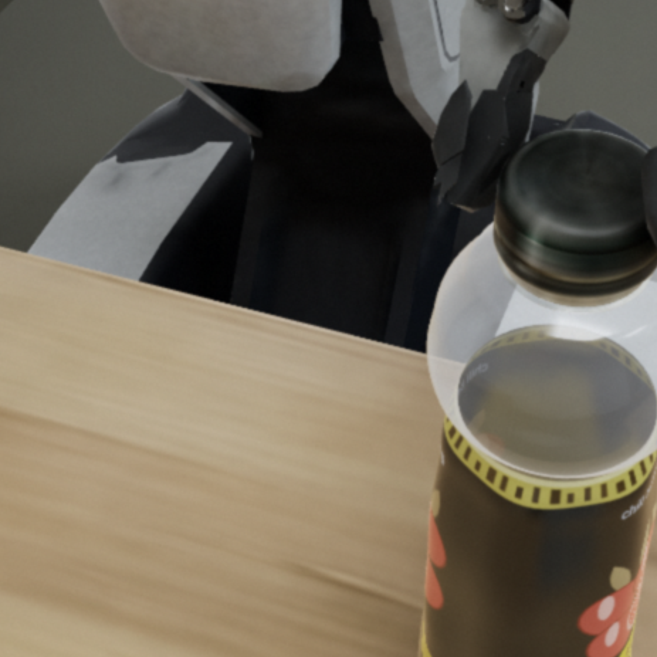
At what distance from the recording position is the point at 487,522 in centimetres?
40.1

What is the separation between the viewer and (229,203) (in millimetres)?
1379

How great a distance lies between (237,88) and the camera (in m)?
1.159

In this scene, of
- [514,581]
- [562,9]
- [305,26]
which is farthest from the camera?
[305,26]

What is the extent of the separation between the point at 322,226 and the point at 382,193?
0.067 meters

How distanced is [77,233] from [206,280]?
126mm

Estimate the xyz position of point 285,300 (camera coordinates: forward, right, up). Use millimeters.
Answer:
(1285, -37, 25)

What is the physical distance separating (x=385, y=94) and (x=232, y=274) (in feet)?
0.978

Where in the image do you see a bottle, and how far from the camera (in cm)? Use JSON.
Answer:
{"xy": [514, 582], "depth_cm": 40.9}

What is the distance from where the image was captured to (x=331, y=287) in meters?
1.273

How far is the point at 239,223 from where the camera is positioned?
1393mm

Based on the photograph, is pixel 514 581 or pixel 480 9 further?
pixel 514 581

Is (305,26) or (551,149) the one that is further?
(305,26)

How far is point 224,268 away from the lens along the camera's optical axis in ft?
4.535

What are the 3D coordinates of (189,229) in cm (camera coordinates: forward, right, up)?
(132.4, -12.6, 9.0)

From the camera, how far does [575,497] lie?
38.4 centimetres

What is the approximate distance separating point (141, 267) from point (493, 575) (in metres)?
0.902

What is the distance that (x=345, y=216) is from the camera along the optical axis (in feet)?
4.116
